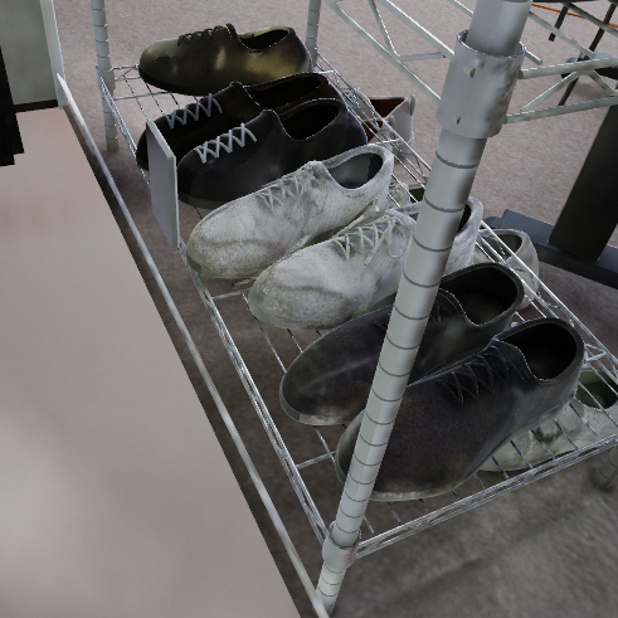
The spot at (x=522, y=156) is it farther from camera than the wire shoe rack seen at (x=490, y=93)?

Yes

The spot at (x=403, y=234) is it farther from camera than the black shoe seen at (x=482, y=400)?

Yes

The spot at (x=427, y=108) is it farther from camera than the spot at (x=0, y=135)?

Yes

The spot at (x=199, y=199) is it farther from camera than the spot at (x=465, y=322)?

Yes

